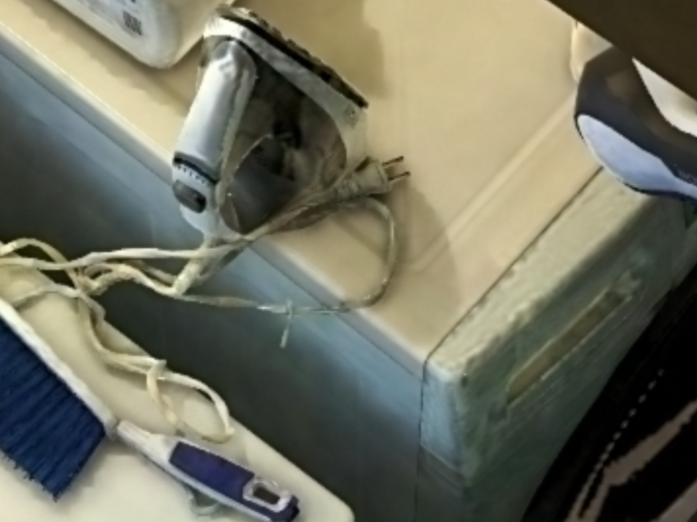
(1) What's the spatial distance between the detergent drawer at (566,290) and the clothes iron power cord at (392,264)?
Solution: Approximately 0.13 metres.
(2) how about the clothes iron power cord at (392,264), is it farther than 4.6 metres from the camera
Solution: Nope
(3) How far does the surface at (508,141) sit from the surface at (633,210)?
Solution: It's about 0.11 metres.
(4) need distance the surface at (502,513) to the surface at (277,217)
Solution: Estimated: 0.36 metres.
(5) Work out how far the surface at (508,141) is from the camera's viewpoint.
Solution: Estimated at 2.81 metres.
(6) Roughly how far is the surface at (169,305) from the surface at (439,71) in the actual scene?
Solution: My estimate is 0.35 metres.
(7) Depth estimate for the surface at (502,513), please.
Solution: Estimated at 2.99 metres.
